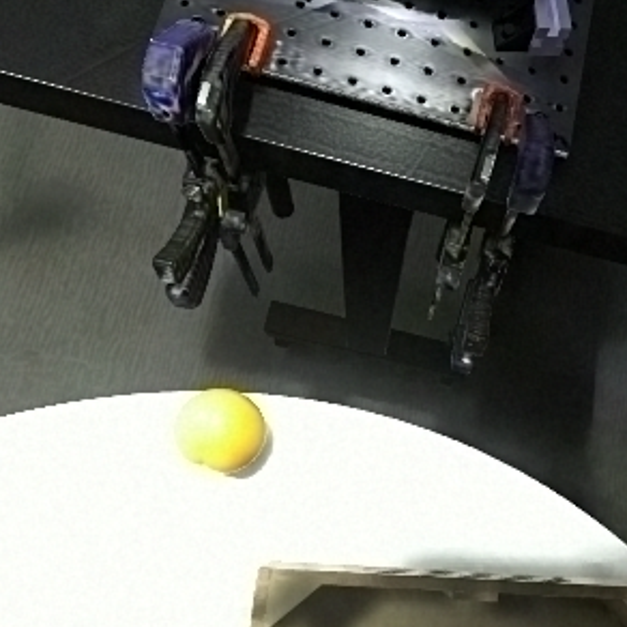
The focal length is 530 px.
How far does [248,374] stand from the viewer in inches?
47.67

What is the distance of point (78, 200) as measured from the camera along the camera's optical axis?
140.7 cm

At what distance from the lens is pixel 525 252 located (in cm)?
126.2

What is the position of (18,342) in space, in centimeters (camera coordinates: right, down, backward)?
(-59.5, 8.9, -128.7)

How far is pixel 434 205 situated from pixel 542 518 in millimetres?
259

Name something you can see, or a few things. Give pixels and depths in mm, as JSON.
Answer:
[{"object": "orange yellow fruit", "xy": [239, 426], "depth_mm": 367}]

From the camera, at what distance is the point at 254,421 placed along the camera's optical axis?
0.375m

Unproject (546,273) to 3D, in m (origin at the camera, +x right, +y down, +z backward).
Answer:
(0.583, -0.089, -1.236)

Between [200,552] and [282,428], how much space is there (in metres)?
0.107

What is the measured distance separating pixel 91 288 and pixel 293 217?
471mm

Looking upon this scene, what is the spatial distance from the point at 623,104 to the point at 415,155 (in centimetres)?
17.8

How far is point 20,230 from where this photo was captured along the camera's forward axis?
1388 millimetres

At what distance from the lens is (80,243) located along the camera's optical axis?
136.5 cm

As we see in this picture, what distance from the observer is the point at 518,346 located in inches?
46.18

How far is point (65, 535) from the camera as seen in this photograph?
397 millimetres
